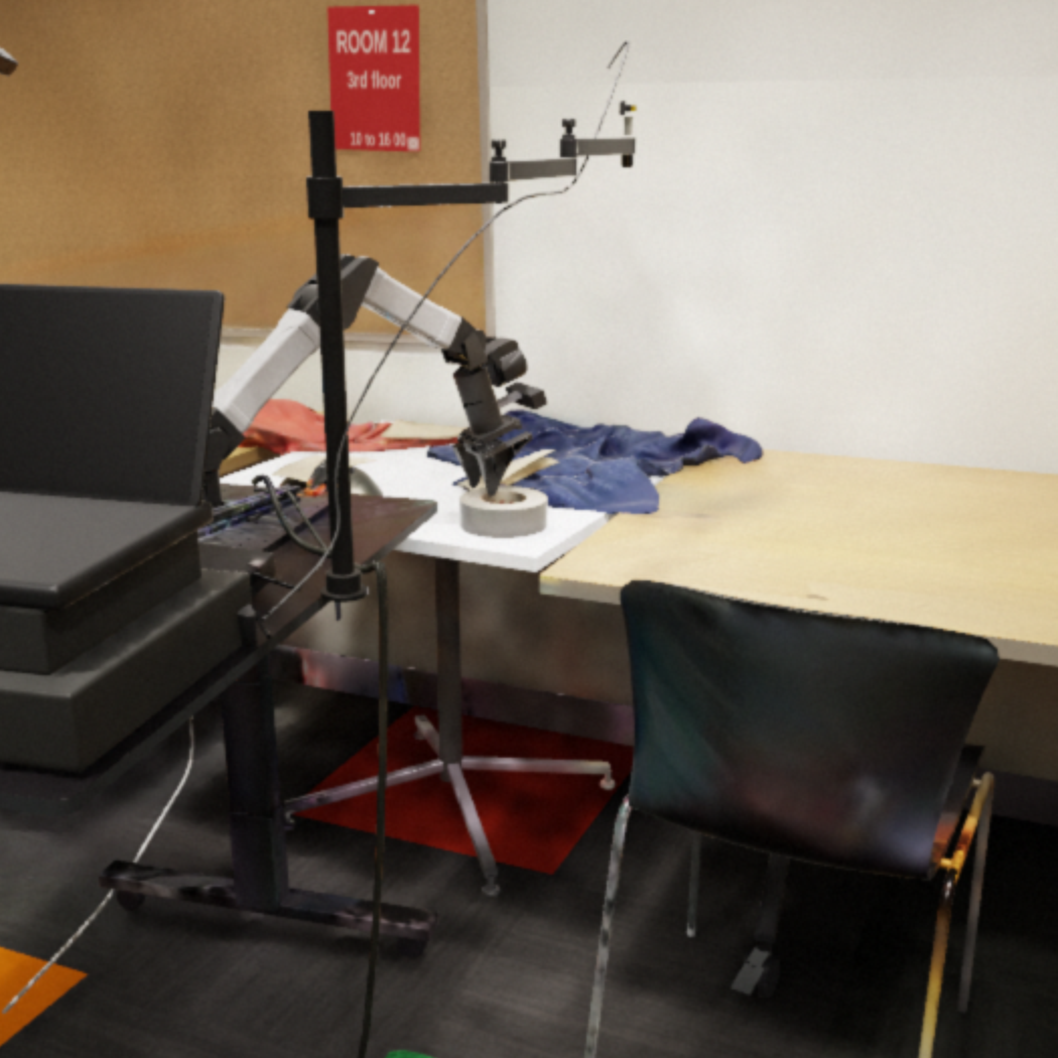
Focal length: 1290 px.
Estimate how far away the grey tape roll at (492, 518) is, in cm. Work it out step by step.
Physical span: about 14.5 cm
Opposite edges: (459, 511), (547, 511)
Apparent span = 547 - 459 = 88 px
Depth = focal length * physical span / apparent span = 1290 * 14.5 / 88 = 212.6 cm
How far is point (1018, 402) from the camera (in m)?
2.415
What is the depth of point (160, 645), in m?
1.267
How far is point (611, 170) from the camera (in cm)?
258.2
